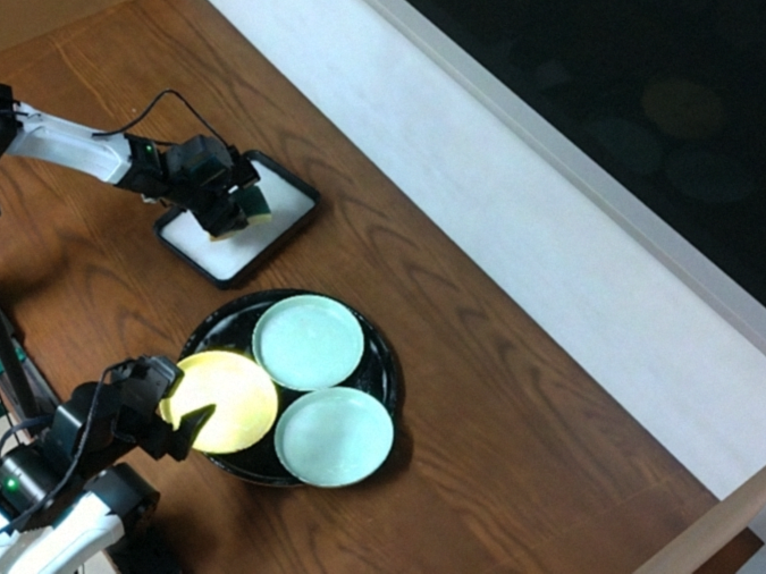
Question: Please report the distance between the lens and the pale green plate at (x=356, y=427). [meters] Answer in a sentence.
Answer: It's 1.58 meters away.

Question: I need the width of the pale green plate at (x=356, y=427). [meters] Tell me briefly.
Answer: Roughly 0.18 meters.

